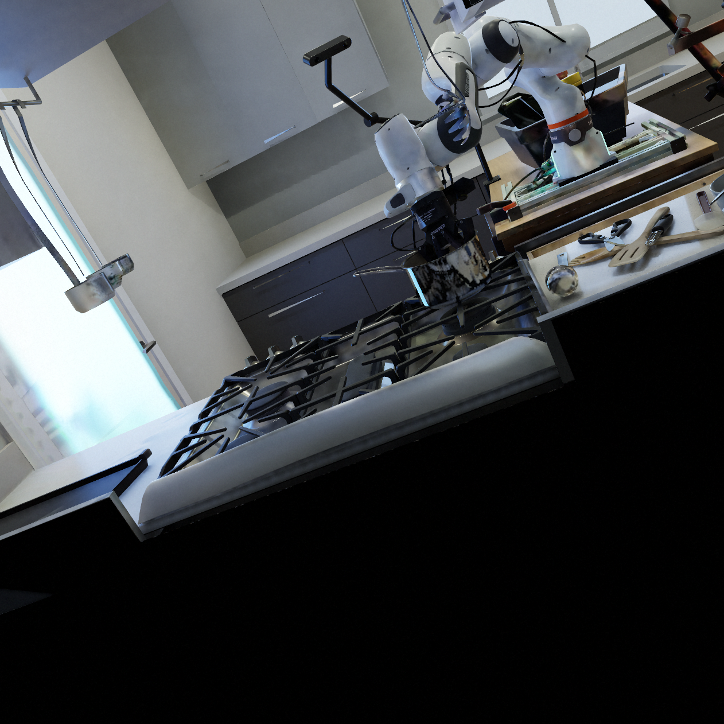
In this image, the depth of the slotted wooden turner at (639, 251) is roughly 1.25 meters.
Relative to the camera, the black stove grate at (494, 266) is deeper than the wooden slotted spoon at (689, 236) by 0.29 meters.
Relative to the camera, the scissors at (615, 230) sits at a depth of 1.43 meters.
Relative to the camera, the pot at (468, 261) sits at a depth of 1.33 meters.
The distance between the lens and point (421, 276) is 1.35 meters.
Point (71, 641) is at a depth of 1.26 meters.
Point (595, 575) has a depth from the camera of 1.09 meters.
